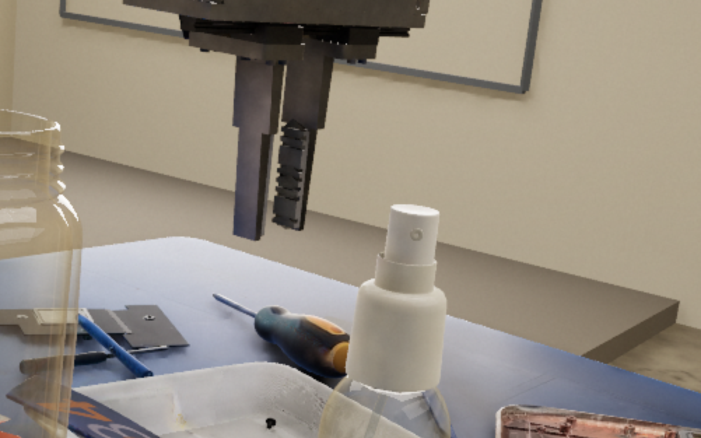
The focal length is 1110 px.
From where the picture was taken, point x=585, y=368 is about 64.4 cm away.
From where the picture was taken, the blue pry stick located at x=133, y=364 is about 54.9 cm away.
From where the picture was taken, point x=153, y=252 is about 80.1 cm away.
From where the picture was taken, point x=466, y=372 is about 61.4 cm away.
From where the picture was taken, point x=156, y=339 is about 60.1 cm away.
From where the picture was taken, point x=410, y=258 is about 31.6 cm away.
